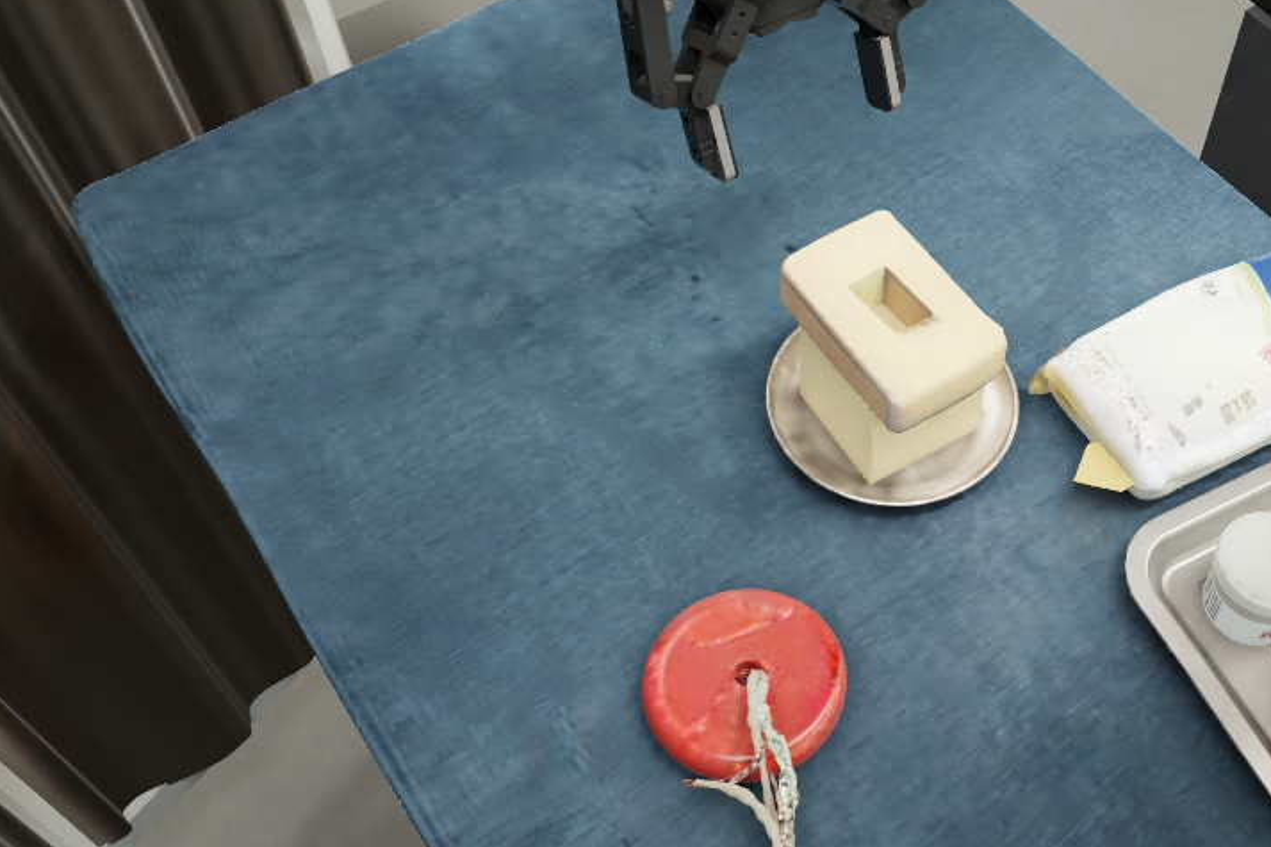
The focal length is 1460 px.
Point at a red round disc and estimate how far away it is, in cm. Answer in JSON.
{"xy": [713, 712], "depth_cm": 67.8}
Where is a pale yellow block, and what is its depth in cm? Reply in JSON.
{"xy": [895, 364], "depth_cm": 69.7}
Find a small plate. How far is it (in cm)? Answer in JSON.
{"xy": [936, 469], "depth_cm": 78.0}
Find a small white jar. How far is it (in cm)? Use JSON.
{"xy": [1230, 616], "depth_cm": 70.8}
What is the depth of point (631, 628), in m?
0.72
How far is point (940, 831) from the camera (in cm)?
66.5
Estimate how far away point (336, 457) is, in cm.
77.7
